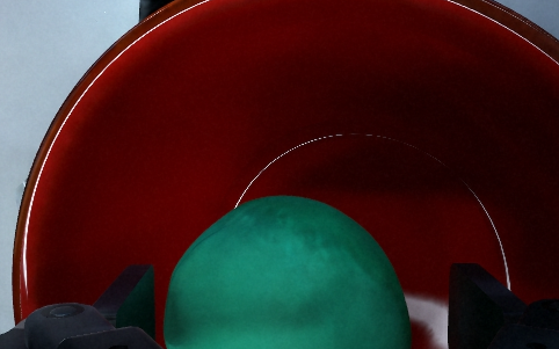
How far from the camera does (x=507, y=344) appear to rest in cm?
8.4

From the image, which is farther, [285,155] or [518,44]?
[285,155]

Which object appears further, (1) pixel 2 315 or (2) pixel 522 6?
(1) pixel 2 315

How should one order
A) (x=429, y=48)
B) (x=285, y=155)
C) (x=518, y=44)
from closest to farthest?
(x=518, y=44) < (x=429, y=48) < (x=285, y=155)

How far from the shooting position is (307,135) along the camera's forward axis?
7.71 inches

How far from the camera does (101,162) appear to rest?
7.00 inches

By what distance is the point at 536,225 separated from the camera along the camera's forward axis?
0.170 meters

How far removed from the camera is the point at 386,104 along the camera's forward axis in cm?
18.1

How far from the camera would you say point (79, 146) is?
0.169 metres

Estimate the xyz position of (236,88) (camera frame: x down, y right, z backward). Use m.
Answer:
(-0.023, -0.012, -0.181)

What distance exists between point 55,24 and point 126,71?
8.0cm

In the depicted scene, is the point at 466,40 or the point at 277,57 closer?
the point at 466,40

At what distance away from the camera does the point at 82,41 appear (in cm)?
22.3

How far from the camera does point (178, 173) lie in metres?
0.195

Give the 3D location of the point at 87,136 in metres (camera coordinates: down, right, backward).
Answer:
(-0.010, -0.048, -0.169)

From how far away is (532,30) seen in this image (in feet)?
0.418

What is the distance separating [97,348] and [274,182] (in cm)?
12.1

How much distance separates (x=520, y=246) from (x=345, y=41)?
0.234ft

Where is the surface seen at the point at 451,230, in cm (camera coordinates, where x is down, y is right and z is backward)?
(1.5, 4.8, -18.6)

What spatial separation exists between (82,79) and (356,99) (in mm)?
71

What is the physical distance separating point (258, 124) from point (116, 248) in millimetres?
54

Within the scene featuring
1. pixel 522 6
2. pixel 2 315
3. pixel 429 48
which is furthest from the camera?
pixel 2 315

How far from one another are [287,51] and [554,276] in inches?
3.46
